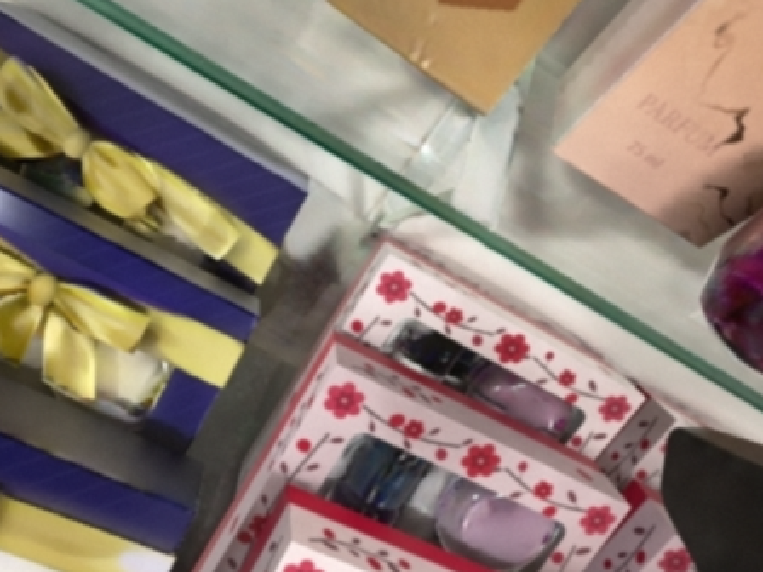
Distance from the jaw tips to pixel (740,343) along the approach axis? (Unit: cm)
=> 10.5
Tell me whether the jaws would still fall short of the dark blue gift box located at (152,368) once pushed 8 centimeters along their axis.
=> yes
Tell me the sideways distance I'd have to cover to line up with the dark blue gift box located at (152,368). (Unit: cm)
=> left by 8.2
With respect to the gripper, is pixel (740,343) located on the left or on the right?
=> right
